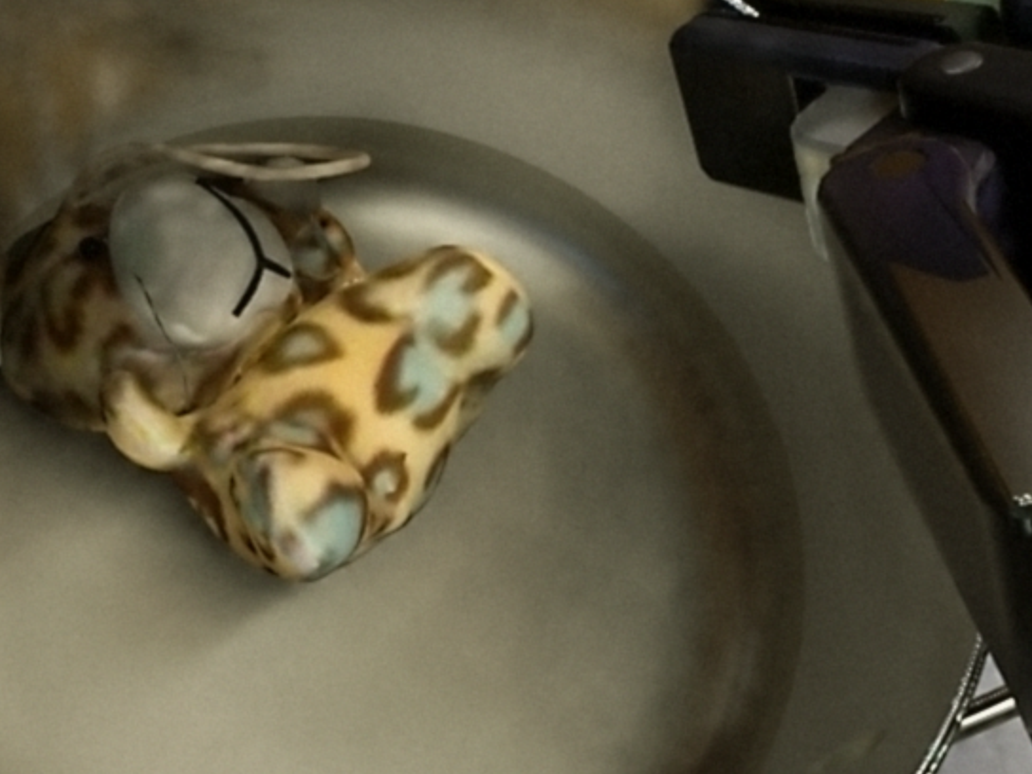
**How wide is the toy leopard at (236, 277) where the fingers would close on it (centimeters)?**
6.2 cm

